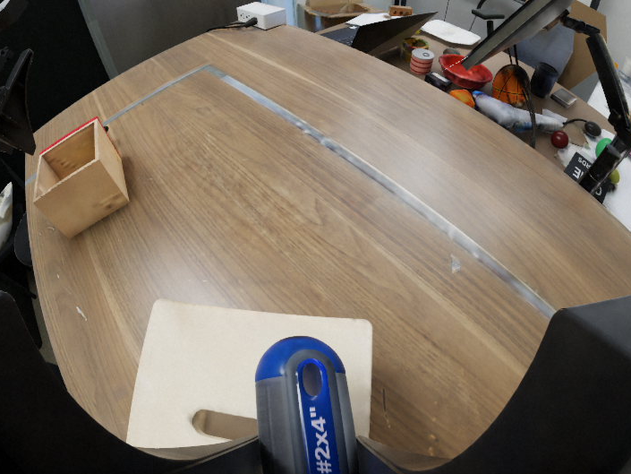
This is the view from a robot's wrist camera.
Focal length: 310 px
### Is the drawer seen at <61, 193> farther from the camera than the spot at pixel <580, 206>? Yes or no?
No

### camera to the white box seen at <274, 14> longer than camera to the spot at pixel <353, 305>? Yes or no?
Yes

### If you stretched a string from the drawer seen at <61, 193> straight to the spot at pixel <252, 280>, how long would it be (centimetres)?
27.8 centimetres

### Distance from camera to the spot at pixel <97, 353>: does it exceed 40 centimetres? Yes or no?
No

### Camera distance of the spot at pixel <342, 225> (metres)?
0.357 metres

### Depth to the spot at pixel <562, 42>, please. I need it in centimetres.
103.5 centimetres

